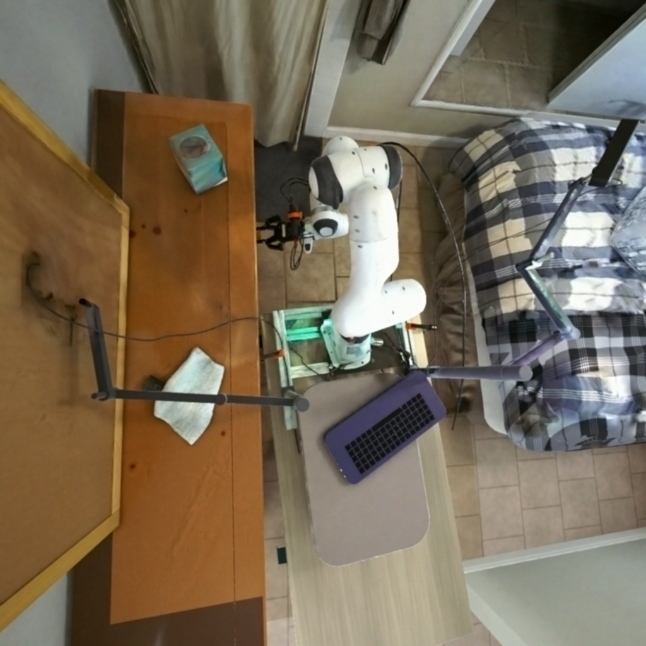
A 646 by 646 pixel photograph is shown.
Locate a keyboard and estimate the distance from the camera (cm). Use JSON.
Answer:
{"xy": [419, 411], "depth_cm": 101.8}

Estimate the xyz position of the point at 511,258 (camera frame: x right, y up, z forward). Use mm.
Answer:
(926, 314, 1624)

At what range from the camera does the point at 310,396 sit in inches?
38.81

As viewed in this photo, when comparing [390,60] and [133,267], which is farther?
[390,60]

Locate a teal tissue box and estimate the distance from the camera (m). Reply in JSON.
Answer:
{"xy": [205, 164], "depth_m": 0.959}

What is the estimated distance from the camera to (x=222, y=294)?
103.6 cm

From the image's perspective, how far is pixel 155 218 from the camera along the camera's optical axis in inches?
40.53

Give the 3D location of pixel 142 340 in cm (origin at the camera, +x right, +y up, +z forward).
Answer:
(-41.3, -4.0, 76.0)

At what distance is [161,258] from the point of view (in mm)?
1016

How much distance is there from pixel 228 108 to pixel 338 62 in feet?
2.729

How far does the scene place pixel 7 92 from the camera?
0.576 meters

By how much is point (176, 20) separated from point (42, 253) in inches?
47.57

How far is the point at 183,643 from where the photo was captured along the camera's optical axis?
2.919ft

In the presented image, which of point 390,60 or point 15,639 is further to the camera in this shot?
point 390,60

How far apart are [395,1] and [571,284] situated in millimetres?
1379

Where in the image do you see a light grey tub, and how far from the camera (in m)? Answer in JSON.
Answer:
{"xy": [384, 516], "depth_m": 0.977}

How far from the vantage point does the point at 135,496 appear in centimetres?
91.6

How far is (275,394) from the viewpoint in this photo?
3.776 ft

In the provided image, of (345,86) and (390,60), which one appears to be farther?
(345,86)

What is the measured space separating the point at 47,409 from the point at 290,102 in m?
1.720
